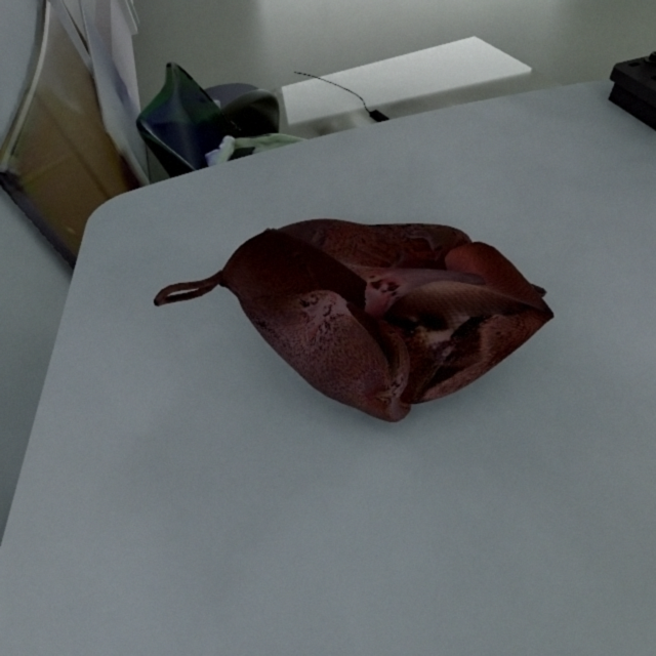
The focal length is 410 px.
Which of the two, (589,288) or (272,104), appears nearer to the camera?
(589,288)

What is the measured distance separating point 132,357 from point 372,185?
0.235m

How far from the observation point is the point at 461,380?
190mm

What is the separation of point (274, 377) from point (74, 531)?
12.5 cm

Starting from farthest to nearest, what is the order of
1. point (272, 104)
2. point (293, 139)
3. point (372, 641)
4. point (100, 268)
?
1. point (272, 104)
2. point (293, 139)
3. point (100, 268)
4. point (372, 641)

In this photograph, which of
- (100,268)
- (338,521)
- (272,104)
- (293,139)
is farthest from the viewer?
(272,104)

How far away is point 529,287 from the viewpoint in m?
0.198

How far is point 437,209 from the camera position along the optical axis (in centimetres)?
32.2

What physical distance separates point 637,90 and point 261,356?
15.64 inches

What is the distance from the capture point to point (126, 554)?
0.193m

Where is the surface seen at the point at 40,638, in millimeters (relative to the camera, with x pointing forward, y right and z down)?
(176, -124, 134)

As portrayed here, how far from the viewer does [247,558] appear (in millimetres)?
186

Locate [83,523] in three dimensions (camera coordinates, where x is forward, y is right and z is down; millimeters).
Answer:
(204, -122, 98)

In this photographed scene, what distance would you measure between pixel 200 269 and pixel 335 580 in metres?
0.228

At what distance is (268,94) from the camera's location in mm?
1560

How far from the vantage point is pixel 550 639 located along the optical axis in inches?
6.16

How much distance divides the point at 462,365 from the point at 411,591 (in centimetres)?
9.8

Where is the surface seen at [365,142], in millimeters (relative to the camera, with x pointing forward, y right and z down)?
(396, 36, -180)

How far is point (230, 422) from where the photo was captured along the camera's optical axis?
0.751 feet

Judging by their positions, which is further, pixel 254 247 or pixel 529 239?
pixel 529 239

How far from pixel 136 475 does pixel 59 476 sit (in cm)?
4.4

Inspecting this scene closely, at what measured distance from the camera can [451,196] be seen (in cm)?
33.0

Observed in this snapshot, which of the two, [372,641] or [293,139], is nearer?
[372,641]
